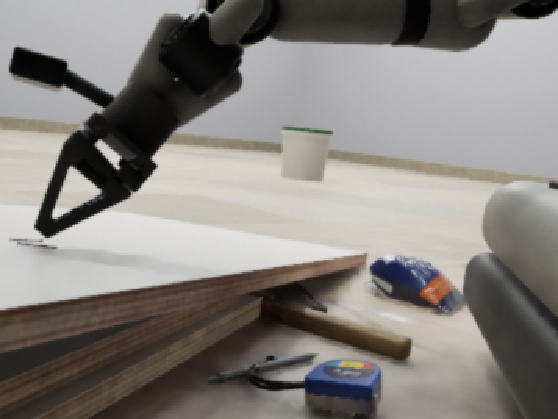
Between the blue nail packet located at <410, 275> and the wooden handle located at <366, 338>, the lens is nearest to the wooden handle.
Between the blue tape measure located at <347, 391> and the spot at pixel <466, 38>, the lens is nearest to the blue tape measure located at <347, 391>.
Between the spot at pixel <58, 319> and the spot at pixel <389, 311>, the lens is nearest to the spot at pixel <58, 319>.
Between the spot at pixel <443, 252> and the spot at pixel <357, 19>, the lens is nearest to the spot at pixel <357, 19>.
